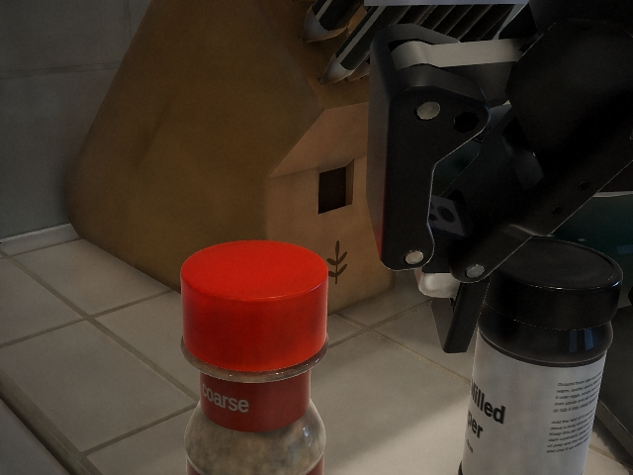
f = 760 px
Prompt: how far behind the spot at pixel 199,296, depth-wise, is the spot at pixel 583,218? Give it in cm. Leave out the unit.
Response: 18.6

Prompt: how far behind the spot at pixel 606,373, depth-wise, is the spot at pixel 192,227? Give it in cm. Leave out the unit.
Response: 8.0

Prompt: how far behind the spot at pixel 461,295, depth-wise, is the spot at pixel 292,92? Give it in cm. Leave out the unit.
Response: 12.8

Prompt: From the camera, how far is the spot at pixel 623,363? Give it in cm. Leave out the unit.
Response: 35.8

